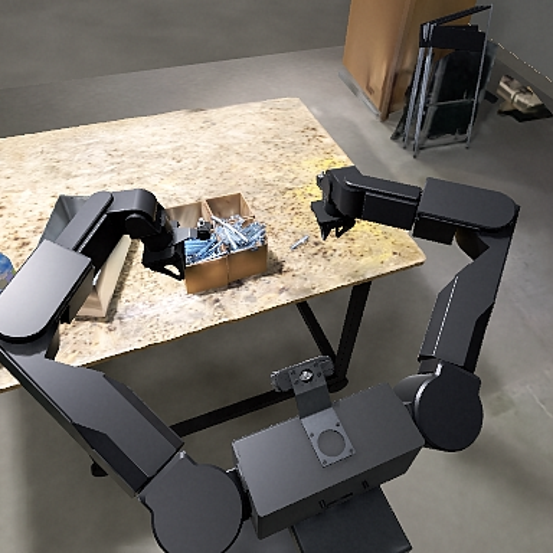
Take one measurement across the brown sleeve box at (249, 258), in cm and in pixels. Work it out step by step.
True size ≈ 11.2 cm
Edge pixels: (227, 265), (267, 254)
Apparent size = √((267 - 227)² + (265 - 254)²) = 41 px
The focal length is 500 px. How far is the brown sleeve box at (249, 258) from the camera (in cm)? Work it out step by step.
Depth = focal length · true size / apparent size = 500 · 11.2 / 41 = 136.6 cm
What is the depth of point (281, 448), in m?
0.705
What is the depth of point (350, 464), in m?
0.696
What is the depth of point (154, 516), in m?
0.636
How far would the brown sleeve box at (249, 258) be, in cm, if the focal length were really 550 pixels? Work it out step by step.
Depth = focal length · true size / apparent size = 550 · 11.2 / 41 = 150.2 cm
